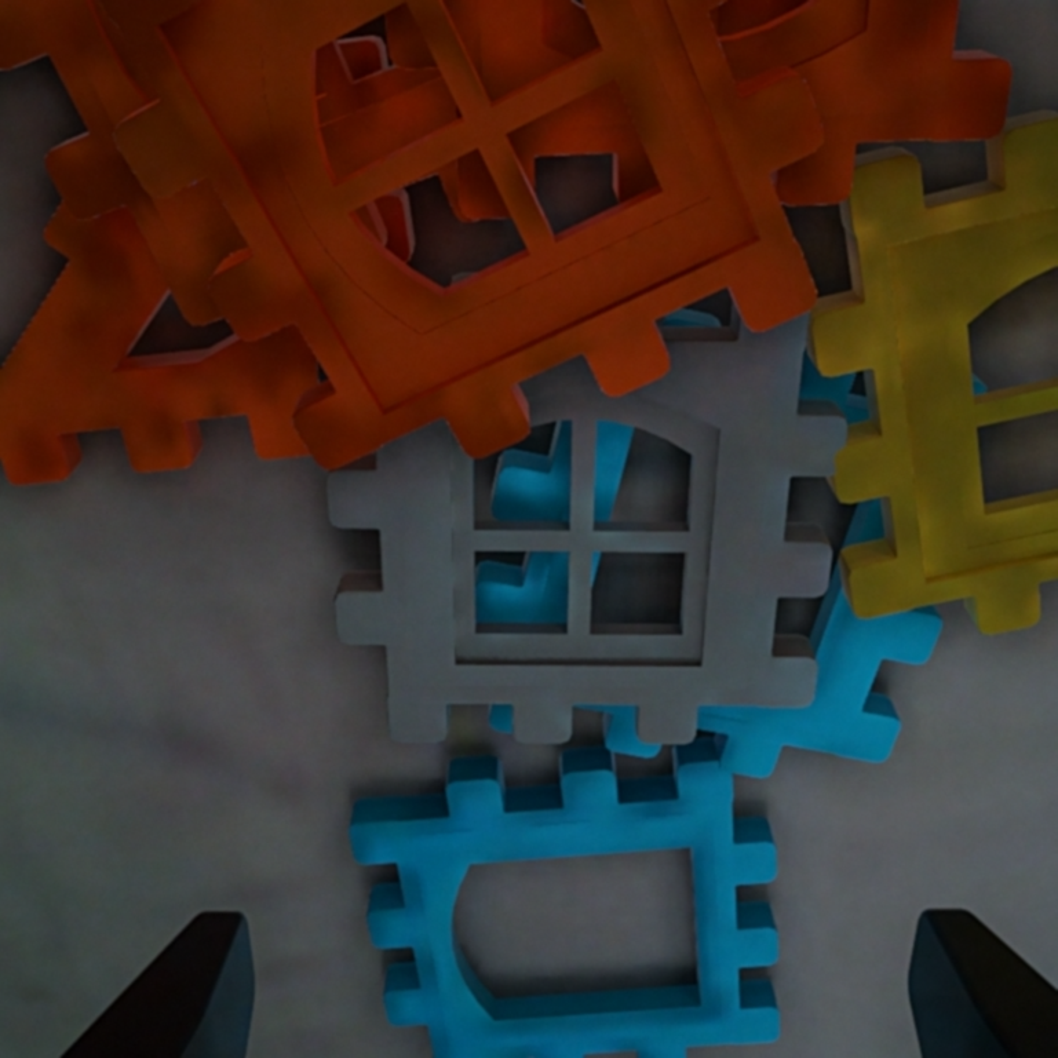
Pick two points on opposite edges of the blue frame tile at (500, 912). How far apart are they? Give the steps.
Real size: about 4.8 cm
Endpoints: (368, 923), (735, 894)
Apparent size = sqrt((735 - 368)^2 + (923 - 894)^2) = 368 px
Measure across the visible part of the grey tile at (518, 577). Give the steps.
Real size: about 5.1 cm
Endpoints: (336, 634), (787, 494)
Apparent size = sqrt((787 - 336)^2 + (634 - 494)^2) = 472 px
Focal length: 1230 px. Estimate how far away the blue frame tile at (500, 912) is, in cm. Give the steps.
Depth = focal length * real size / apparent size = 1230 * 4.8 / 368 = 16.0 cm
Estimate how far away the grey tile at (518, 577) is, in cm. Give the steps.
Depth = focal length * real size / apparent size = 1230 * 5.1 / 472 = 13.3 cm
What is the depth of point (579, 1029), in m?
0.171
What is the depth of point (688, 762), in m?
0.152
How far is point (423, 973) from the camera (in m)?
0.167
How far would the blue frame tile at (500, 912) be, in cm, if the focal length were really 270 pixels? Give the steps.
Depth = focal length * real size / apparent size = 270 * 4.8 / 368 = 3.5 cm
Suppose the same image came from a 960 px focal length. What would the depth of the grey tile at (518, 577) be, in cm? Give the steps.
Depth = focal length * real size / apparent size = 960 * 5.1 / 472 = 10.4 cm
